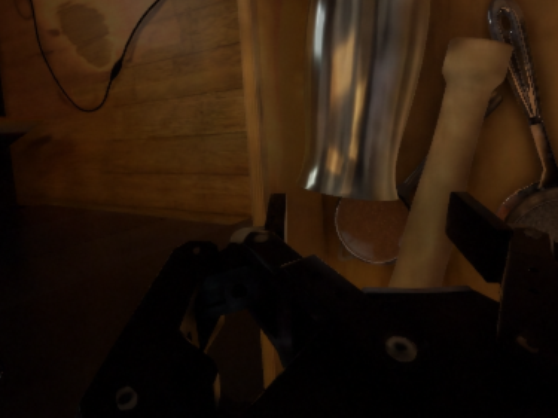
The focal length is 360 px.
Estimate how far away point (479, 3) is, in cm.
25.6
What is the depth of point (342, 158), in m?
0.23
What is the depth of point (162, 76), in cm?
130.5
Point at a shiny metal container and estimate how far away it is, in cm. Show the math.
Location: (384, 2)
Endpoints: (303, 61), (419, 76)
Apparent span = sqrt((419 - 303)**2 + (76 - 61)**2) = 117 px
Physical span ~ 7.6 cm
Distance from the camera = focal length * physical span / apparent span = 360 * 7.6 / 117 = 23.4 cm
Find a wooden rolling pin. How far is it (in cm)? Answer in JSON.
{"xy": [463, 98], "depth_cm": 23.3}
